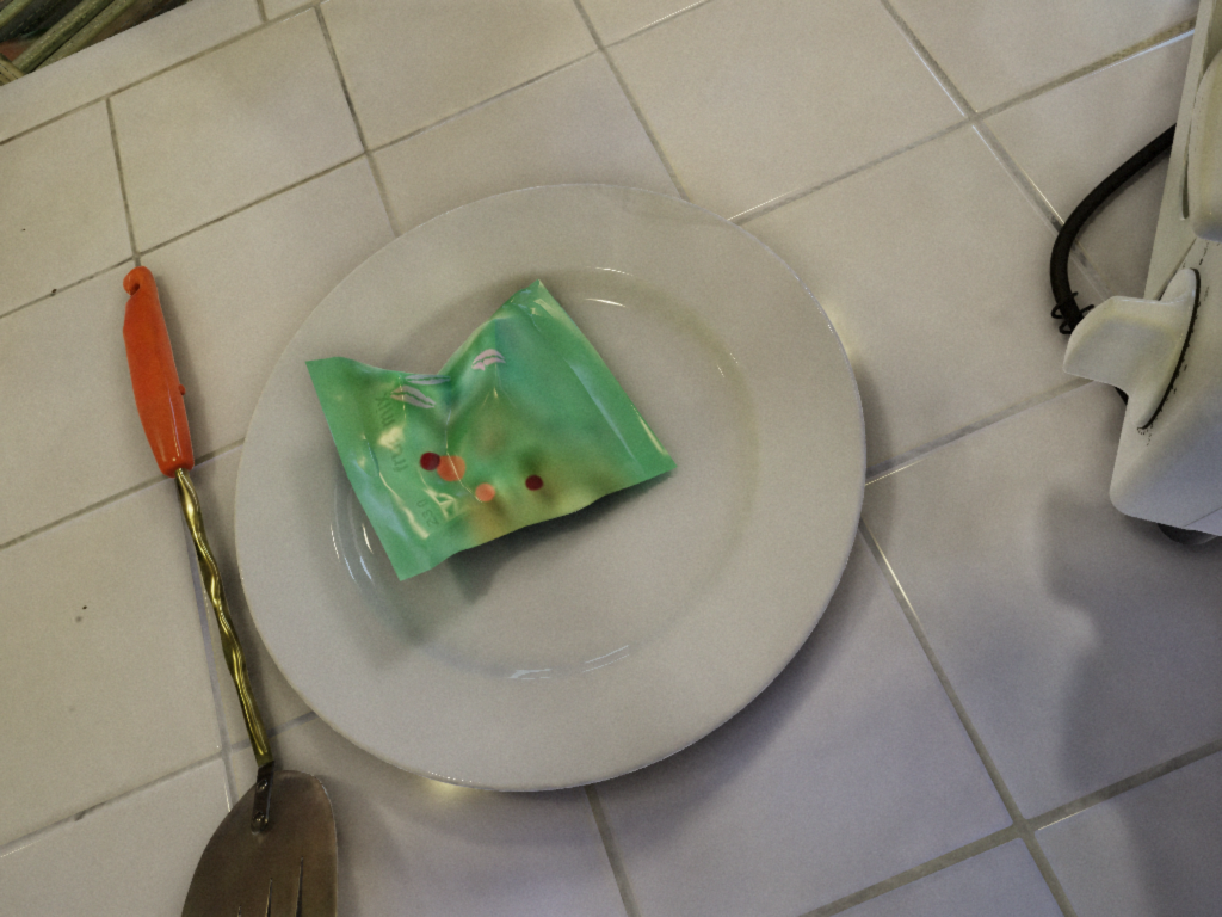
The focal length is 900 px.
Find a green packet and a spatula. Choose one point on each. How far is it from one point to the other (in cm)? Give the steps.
Green packet: pixel (461, 428), depth ≈ 29.3 cm
Spatula: pixel (265, 832), depth ≈ 27.7 cm
Difference across the image ≈ 13.8 cm
Depth difference = 29.3 - 27.7 = 1.6 cm
Total distance = sqrt(difference across the image^2 + depth difference^2) = sqrt(13.8^2 + 1.6^2) = 13.9 cm
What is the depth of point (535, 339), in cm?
31.4
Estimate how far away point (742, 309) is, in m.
0.30
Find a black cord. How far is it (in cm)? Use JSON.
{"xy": [1092, 201], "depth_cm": 31.2}
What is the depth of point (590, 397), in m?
0.31
